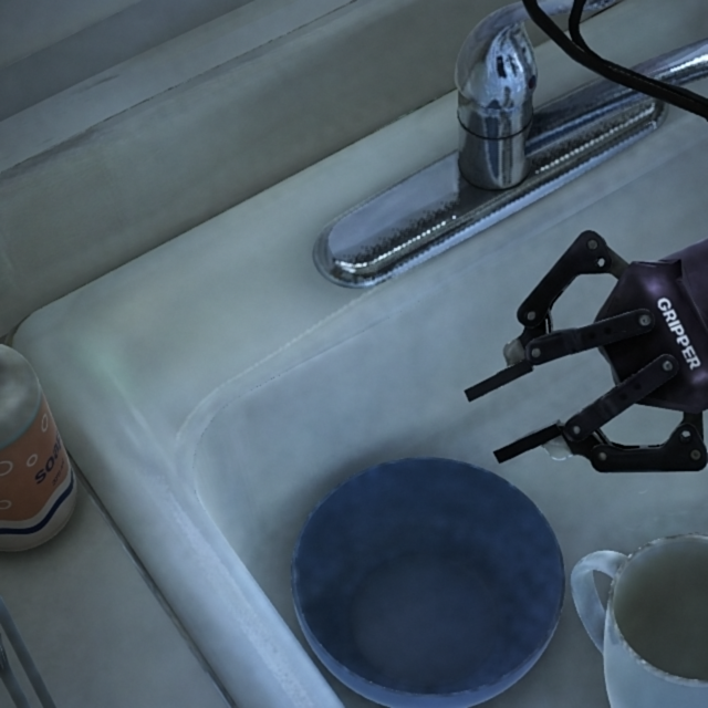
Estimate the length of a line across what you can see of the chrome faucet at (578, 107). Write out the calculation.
Actual span ~ 2.3 cm
Edge pixels: (572, 94), (589, 128)
Span in the image = sqrt((589 - 572)**2 + (128 - 94)**2) = 38 px
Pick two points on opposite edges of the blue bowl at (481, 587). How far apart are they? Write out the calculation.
Actual span ~ 17.0 cm
Edge pixels: (291, 582), (565, 582)
Span in the image = 565 - 291 = 274 px
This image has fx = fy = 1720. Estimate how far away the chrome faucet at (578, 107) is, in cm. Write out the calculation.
Distance = focal length * actual span / span in the image = 1720 * 2.3 / 38 = 104.1 cm
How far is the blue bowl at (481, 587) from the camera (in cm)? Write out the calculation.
Distance = focal length * actual span / span in the image = 1720 * 17.0 / 274 = 106.7 cm
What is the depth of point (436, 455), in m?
1.156
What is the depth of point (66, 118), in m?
1.020
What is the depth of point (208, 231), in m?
1.064
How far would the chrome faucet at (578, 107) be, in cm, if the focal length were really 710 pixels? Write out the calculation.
Distance = focal length * actual span / span in the image = 710 * 2.3 / 38 = 43.0 cm
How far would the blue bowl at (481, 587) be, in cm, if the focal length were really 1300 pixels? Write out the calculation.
Distance = focal length * actual span / span in the image = 1300 * 17.0 / 274 = 80.7 cm
